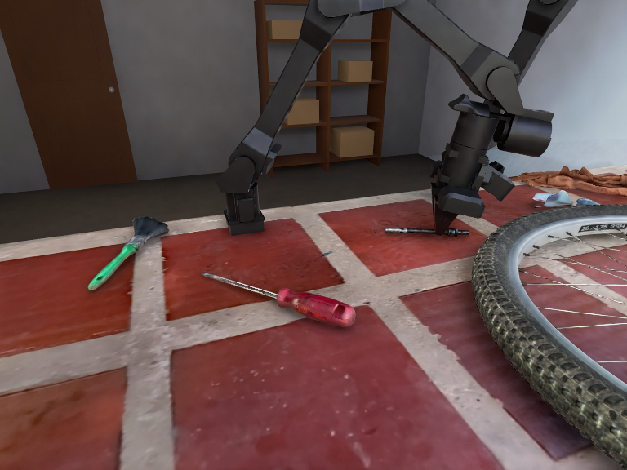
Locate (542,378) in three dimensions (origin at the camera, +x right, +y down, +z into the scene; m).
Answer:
(0.200, 0.125, 0.344)

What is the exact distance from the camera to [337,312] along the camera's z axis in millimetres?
457

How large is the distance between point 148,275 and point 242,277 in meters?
0.137

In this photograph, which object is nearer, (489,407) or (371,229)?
(489,407)

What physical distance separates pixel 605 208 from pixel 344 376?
0.575 metres

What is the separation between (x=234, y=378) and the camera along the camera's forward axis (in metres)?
0.401

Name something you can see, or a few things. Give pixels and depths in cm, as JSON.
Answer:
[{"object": "red handled screwdriver", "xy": [336, 312], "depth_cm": 45.7}, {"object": "orange brown rag", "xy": [615, 184], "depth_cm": 89.7}, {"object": "bicycle wheel", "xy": [606, 428], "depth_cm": 29.4}, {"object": "green handled brush", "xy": [145, 224], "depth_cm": 66.2}]

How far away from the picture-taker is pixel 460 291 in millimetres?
536

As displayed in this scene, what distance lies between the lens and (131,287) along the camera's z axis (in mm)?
547

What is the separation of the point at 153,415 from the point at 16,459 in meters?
0.105

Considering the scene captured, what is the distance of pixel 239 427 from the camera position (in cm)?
34.9

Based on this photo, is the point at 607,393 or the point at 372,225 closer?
the point at 607,393

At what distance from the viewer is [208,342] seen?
0.449m

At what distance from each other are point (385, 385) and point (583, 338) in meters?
0.247

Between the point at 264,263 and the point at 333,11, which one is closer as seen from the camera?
the point at 333,11

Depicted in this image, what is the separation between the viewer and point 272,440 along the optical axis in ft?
1.109

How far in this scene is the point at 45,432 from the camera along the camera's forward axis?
0.346 m

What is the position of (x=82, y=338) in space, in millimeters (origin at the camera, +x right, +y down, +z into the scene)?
(-268, 119, 455)
